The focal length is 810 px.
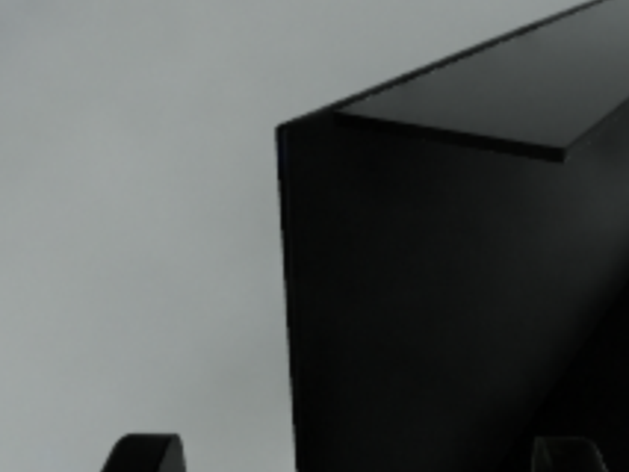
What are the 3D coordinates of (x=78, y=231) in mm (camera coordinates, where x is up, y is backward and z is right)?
(2, -332, -92)

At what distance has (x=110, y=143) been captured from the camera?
0.32 meters

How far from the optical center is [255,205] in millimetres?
330

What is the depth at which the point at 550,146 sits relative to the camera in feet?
0.24

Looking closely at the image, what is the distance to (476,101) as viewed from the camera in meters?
0.09

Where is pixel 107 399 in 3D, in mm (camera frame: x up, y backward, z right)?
(-72, -364, -89)

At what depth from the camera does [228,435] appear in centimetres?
37.3

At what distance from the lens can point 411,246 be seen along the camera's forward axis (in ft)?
0.36

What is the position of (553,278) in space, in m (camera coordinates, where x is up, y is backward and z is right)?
(-0.009, -0.168, 0.051)

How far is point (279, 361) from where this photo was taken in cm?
35.9

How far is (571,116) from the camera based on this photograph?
0.267ft

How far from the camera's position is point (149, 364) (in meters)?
0.36
